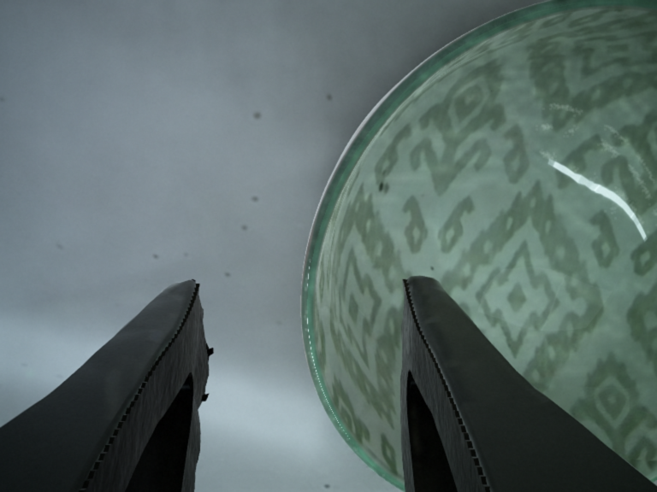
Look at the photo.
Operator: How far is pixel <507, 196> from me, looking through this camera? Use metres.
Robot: 0.194 m.
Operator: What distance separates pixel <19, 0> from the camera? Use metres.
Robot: 0.168 m.
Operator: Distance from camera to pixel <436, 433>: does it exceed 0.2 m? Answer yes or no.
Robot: No.
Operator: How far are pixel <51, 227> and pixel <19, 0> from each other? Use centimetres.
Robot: 5.4 cm.
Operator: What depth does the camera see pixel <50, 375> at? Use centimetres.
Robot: 19.8 cm.
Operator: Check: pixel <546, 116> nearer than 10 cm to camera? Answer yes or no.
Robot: No.
